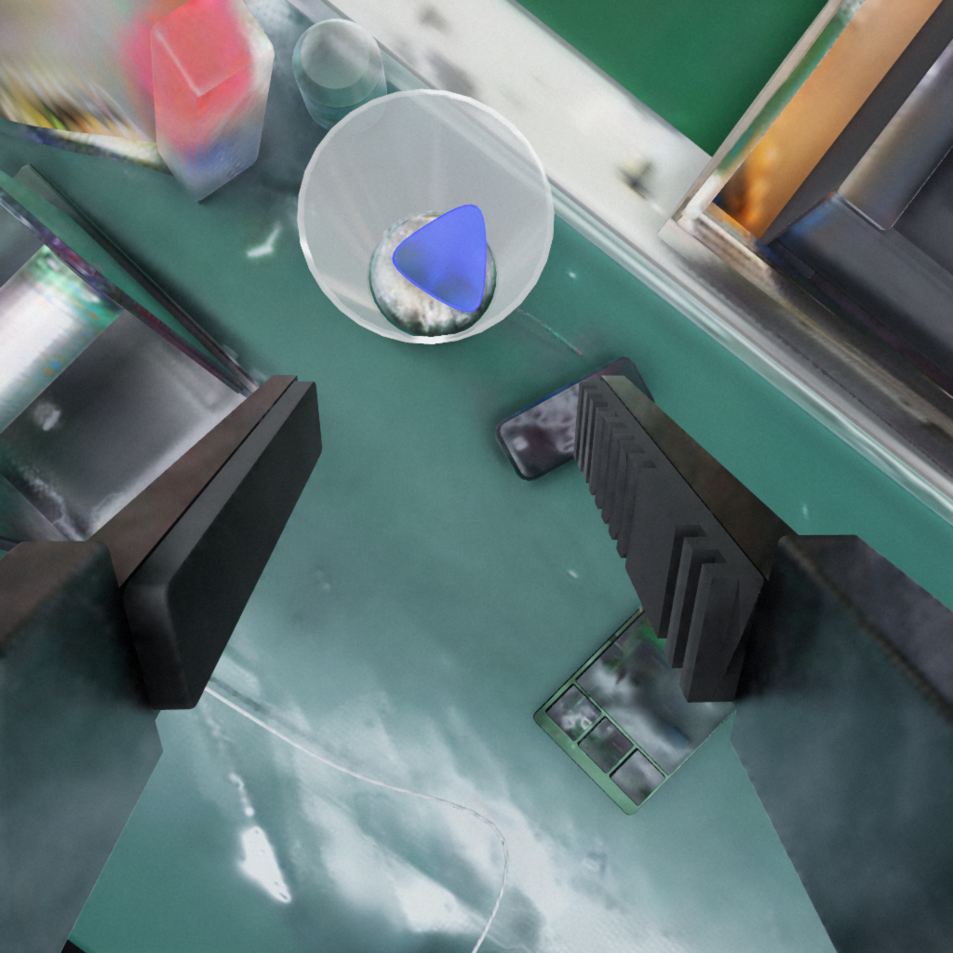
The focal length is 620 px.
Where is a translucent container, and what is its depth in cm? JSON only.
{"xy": [468, 159], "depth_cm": 20.9}
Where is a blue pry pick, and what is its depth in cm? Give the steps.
Pixel: (450, 261)
Edge pixels: (427, 223), (480, 302)
Span in pixels = √((480 - 427)² + (302 - 223)²) = 95 px
Actual span ≈ 3.4 cm
Depth = focal length · actual span / span in pixels = 620 · 3.4 / 95 = 22.2 cm
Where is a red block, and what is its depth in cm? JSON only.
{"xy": [229, 52], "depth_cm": 18.4}
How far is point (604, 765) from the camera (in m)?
0.24
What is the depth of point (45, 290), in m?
0.17
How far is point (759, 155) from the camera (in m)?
0.24
